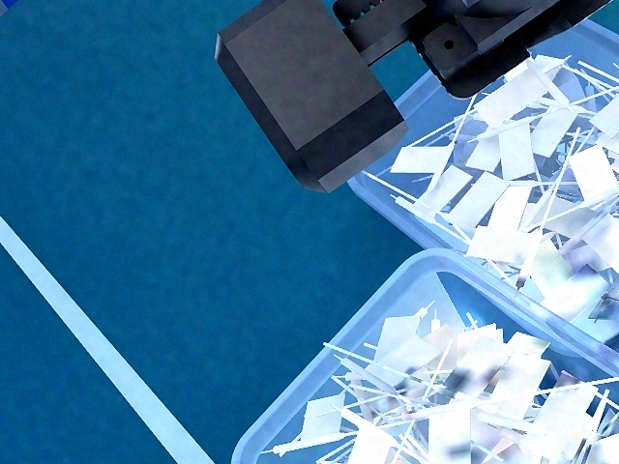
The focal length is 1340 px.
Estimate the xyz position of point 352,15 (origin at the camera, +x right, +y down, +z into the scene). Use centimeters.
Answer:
(1.4, -7.0, 43.7)

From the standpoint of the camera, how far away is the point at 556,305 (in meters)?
0.524

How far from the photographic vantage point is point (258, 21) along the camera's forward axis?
429mm

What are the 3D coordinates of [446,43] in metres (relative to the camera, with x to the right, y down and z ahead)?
(0.044, -0.060, 0.430)

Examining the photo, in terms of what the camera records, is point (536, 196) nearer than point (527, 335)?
No

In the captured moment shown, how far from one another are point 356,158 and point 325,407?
114mm

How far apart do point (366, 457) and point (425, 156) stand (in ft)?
0.584

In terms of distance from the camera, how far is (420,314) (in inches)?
20.41

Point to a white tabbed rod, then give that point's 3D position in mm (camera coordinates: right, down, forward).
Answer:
(515,100), at (77, -49, 502)

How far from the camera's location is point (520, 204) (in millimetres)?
564

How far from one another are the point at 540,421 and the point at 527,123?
17.6 centimetres

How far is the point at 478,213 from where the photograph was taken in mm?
569

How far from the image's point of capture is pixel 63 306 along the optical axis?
2.294 ft

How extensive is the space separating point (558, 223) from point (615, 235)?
0.085 feet

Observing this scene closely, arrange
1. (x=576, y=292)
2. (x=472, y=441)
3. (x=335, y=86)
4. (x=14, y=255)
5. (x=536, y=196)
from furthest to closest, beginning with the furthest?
1. (x=14, y=255)
2. (x=536, y=196)
3. (x=576, y=292)
4. (x=472, y=441)
5. (x=335, y=86)

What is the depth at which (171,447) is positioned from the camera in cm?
61.2

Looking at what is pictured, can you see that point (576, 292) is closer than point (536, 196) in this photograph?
Yes

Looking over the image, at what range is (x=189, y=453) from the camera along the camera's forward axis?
60.5cm
